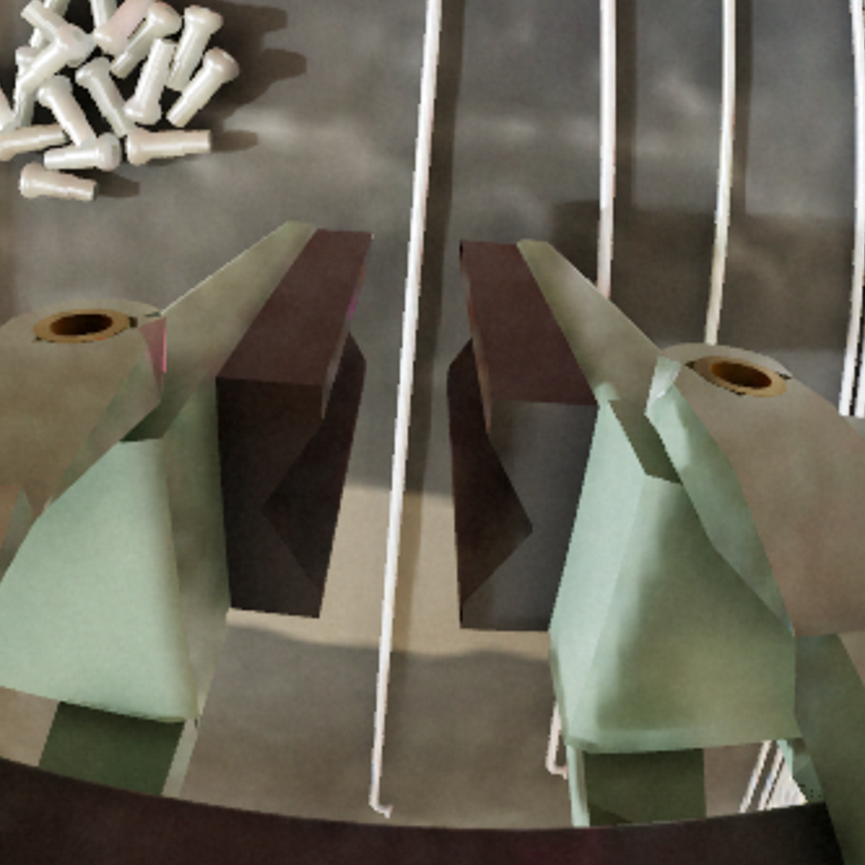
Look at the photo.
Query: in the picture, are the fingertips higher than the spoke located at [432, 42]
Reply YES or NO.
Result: NO
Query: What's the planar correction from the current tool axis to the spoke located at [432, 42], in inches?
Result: right 0.1 in, up 1.5 in
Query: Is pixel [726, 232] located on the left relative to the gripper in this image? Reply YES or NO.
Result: NO
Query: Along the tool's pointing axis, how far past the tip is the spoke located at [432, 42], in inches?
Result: 0.8 in
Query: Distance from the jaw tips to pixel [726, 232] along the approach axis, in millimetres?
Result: 22 mm
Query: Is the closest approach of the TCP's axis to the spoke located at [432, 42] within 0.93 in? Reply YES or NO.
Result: NO
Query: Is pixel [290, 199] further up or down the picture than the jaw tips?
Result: up
